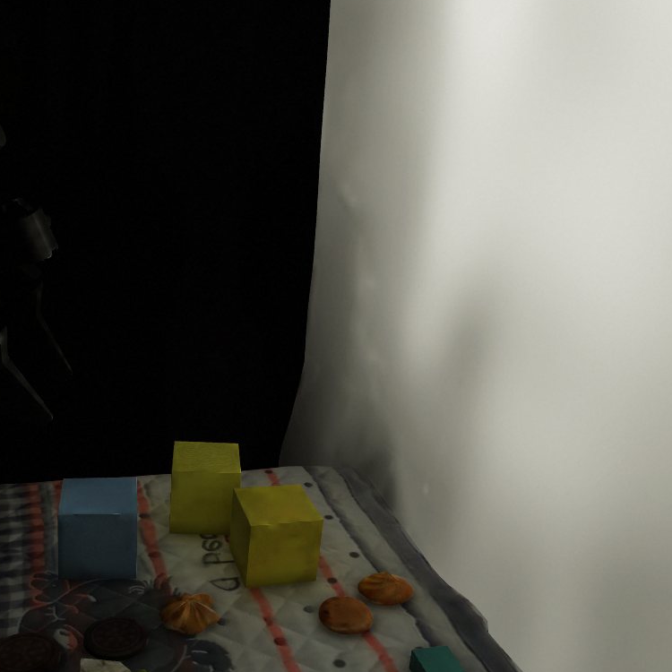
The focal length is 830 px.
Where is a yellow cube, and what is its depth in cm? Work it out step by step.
Pixel: (282, 553)
Edge pixels: (273, 485), (279, 585)
Span in the image = sqrt((279 - 273)**2 + (585 - 485)**2) = 100 px
Physical span ~ 8.2 cm
Distance from the camera = focal length * physical span / span in the image = 830 * 8.2 / 100 = 68.1 cm
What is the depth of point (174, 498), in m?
0.72
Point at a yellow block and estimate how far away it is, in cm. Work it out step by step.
Pixel: (209, 513)
Edge pixels: (203, 534), (207, 442)
Span in the image = sqrt((207 - 203)**2 + (534 - 442)**2) = 92 px
Physical span ~ 8.4 cm
Distance from the camera = focal length * physical span / span in the image = 830 * 8.4 / 92 = 75.8 cm
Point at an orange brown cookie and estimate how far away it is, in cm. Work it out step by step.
Pixel: (360, 619)
Edge pixels: (318, 615), (372, 615)
Span in the image = 372 - 318 = 54 px
Physical span ~ 4.2 cm
Distance from the camera = focal length * physical span / span in the image = 830 * 4.2 / 54 = 64.6 cm
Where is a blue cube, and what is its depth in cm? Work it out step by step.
Pixel: (98, 551)
Edge pixels: (97, 477), (97, 578)
Span in the image = 578 - 477 = 101 px
Physical span ~ 8.2 cm
Distance from the camera = focal length * physical span / span in the image = 830 * 8.2 / 101 = 67.4 cm
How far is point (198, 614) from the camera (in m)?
0.62
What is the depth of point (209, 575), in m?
0.68
